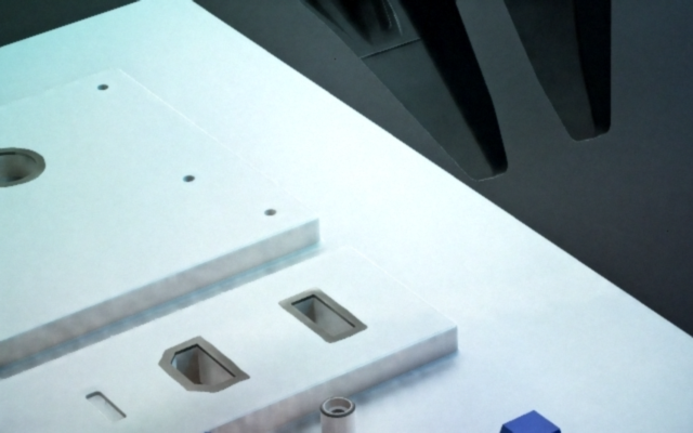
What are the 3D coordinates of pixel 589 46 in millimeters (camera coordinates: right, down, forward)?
(51, -36, 595)

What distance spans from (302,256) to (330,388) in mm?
72

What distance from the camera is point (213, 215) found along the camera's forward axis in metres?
0.757

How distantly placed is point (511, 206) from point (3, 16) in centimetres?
20.2

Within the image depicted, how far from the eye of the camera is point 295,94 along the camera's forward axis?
0.832 m

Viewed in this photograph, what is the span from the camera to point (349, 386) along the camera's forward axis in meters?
0.693

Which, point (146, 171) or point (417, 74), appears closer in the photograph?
point (417, 74)

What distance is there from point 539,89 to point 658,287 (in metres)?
0.114

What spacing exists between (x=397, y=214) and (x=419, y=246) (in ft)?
0.058

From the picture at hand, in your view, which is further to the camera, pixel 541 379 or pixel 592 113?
pixel 541 379

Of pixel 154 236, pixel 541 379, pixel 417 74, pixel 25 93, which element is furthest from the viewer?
pixel 25 93

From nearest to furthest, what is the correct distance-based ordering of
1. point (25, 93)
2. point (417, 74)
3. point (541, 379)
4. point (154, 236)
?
point (417, 74) < point (541, 379) < point (154, 236) < point (25, 93)

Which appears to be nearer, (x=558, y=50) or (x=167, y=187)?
(x=558, y=50)

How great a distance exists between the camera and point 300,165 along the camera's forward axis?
0.796m

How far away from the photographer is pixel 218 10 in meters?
0.895

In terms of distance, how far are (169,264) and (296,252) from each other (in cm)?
3.7

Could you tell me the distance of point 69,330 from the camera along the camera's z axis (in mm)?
721

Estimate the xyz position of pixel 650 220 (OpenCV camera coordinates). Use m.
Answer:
(0.084, 0.001, 0.774)

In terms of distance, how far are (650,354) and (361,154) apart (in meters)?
0.129

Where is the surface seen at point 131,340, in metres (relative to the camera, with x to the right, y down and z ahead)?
(-0.054, 0.031, 0.707)

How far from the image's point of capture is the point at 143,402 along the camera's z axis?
68.3 centimetres

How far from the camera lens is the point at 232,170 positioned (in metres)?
0.777

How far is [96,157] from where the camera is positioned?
78.7 cm
